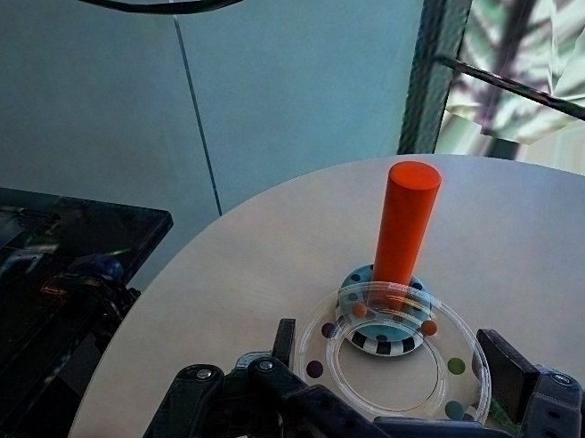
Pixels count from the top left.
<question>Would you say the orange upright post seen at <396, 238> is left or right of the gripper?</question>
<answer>Easy: right.</answer>
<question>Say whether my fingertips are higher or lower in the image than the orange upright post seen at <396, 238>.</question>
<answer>The fingertips are lower in the image.</answer>
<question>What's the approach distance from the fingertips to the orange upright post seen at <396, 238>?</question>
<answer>Something like 134 mm.</answer>
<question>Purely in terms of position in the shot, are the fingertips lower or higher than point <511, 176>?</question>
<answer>The fingertips are lower in the shot.</answer>
